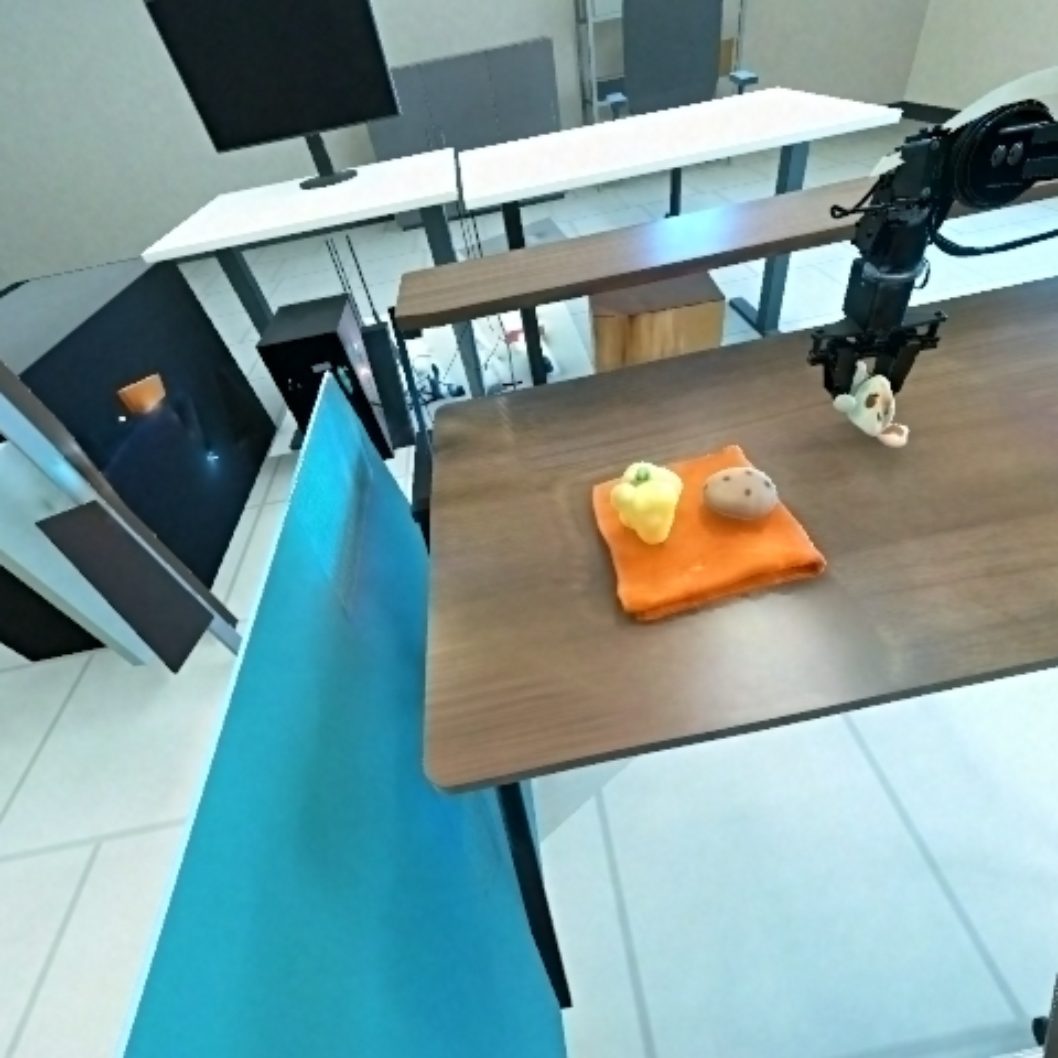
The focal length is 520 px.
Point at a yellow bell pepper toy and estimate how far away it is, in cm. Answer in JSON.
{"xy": [646, 483], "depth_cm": 37.7}
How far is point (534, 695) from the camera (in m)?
0.346
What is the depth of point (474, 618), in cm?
39.8
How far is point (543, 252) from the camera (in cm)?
58.1
